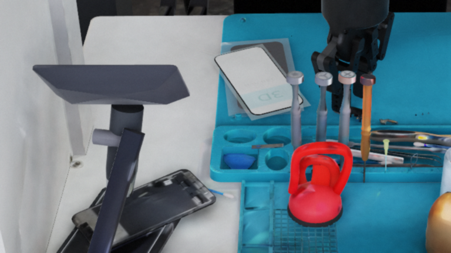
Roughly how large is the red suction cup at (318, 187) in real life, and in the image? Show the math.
Actual size ≈ 9.1 cm
Opposite edges: (315, 227), (323, 141)
Apparent size = √((323 − 315)² + (227 − 141)²) = 86 px
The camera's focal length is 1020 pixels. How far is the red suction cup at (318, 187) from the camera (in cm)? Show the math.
Distance from the camera = focal length × actual size ÷ apparent size = 1020 × 9.1 ÷ 86 = 107.9 cm
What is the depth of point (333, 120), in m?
1.210
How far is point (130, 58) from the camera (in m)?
1.343
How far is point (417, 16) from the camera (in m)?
1.398
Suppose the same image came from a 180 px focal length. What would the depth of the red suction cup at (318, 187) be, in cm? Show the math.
Distance from the camera = focal length × actual size ÷ apparent size = 180 × 9.1 ÷ 86 = 19.0 cm
